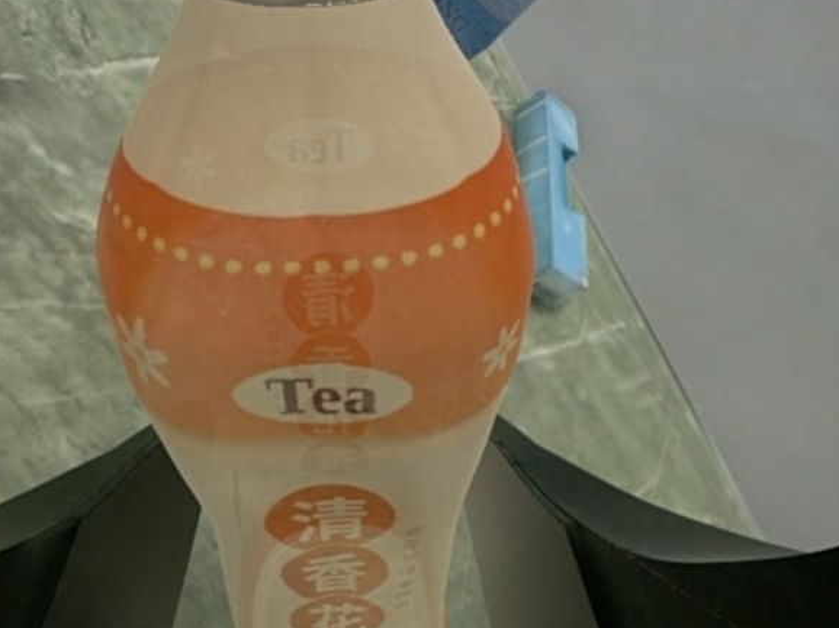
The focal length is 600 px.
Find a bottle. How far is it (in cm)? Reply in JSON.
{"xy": [330, 456], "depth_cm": 8.2}
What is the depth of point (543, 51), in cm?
52.9
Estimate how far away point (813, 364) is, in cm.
46.9
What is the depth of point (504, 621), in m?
0.106
